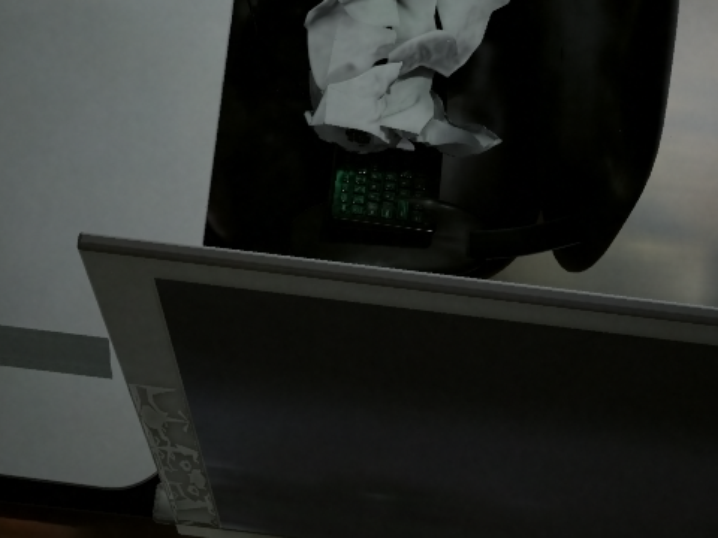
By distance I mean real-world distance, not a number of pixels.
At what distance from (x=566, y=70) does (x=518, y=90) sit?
318 mm

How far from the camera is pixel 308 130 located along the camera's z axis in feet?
13.812

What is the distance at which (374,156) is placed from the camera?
158.71 inches

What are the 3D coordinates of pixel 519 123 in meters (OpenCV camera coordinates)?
(0.218, -0.198, 4.235)

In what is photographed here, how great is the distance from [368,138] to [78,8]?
412 millimetres

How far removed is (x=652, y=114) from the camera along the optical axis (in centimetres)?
366.6

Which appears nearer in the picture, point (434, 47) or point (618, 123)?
point (618, 123)

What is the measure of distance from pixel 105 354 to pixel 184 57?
3.718 feet

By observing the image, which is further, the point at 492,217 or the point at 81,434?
the point at 492,217

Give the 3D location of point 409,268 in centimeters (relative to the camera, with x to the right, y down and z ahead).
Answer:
(6.4, -0.1, 395.5)

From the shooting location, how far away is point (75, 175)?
3.925 m

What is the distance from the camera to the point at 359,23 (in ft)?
13.240

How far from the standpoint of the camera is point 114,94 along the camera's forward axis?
3.951m

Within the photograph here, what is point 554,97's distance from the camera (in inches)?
157.49

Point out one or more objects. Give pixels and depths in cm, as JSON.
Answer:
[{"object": "white cloth", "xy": [341, 72], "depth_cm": 400.4}]

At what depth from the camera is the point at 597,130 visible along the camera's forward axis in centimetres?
380.4

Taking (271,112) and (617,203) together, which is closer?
(617,203)

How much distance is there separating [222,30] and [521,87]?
0.489 metres
